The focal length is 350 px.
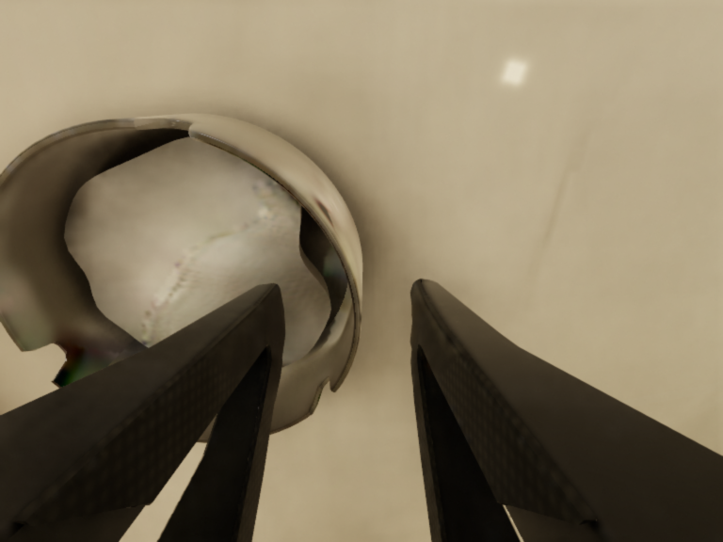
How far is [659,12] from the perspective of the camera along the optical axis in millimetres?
78

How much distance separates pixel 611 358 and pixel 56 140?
15.9cm

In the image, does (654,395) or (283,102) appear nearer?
(283,102)

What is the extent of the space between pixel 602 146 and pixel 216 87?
0.320 feet

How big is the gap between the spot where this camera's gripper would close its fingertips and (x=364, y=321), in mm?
33

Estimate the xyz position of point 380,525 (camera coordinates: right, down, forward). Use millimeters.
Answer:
(9, 118, 164)

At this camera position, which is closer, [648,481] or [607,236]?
[648,481]

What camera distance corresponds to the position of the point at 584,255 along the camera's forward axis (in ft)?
0.338

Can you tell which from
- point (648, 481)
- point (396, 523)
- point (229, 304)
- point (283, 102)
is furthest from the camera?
point (396, 523)

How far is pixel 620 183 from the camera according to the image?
94 millimetres

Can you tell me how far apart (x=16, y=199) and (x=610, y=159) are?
0.137 m

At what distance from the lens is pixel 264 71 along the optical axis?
8.3 cm

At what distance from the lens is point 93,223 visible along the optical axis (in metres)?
0.090

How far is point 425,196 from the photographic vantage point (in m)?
0.096

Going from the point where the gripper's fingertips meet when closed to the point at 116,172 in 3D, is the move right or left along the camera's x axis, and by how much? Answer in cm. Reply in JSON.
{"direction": "left", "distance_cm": 5.4}

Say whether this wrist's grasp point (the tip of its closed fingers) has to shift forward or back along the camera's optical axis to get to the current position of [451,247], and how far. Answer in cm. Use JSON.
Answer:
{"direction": "forward", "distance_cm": 1.9}

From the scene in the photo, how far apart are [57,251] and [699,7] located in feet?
0.533

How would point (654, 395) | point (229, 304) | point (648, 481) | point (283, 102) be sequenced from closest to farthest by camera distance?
point (648, 481) → point (229, 304) → point (283, 102) → point (654, 395)

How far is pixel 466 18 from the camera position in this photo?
0.257ft

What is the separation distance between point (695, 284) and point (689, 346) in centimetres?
2.5

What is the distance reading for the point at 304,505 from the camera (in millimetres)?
158

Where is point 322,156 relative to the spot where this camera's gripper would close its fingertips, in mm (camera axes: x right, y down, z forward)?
(-7, -37, 9)

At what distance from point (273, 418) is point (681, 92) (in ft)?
0.432

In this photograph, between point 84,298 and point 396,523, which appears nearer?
point 84,298

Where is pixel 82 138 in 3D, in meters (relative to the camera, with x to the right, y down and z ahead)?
(-0.053, -0.025, 0.066)

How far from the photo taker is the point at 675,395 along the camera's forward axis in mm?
126

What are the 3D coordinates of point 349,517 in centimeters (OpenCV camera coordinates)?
(-0.5, 11.3, 16.1)
